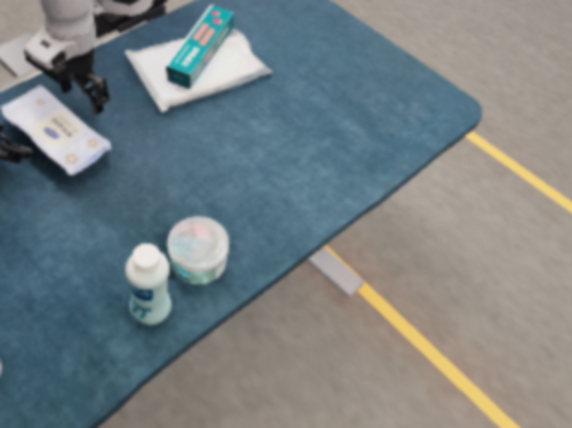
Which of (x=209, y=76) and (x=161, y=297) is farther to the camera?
(x=209, y=76)

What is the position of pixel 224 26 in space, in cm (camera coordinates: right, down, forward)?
(-13.7, -41.0, 148.4)

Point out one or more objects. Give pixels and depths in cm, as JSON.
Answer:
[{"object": "tissue pack", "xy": [56, 124], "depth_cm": 131.0}, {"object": "yogurt drink bottle", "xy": [150, 297], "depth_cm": 110.0}, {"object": "teal wafer box", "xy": [198, 52], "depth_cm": 143.2}]

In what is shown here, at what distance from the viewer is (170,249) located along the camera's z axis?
3.877 feet

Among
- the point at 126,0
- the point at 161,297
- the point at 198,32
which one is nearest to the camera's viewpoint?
the point at 161,297

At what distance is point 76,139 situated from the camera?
129.5 cm

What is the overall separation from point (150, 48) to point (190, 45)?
12.9 centimetres

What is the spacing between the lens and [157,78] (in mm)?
1461

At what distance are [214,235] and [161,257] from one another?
0.151m

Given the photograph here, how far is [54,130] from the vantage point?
51.24 inches

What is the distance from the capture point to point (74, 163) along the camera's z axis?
126.1 centimetres

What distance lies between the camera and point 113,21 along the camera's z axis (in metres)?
1.580

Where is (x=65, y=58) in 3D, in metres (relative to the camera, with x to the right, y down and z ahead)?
(-0.398, -0.279, 1.205)

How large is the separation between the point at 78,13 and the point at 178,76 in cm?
30.1

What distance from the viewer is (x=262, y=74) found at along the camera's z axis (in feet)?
5.032

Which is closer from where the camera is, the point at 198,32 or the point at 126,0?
the point at 126,0

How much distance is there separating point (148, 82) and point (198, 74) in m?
0.111

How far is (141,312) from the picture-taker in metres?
1.141
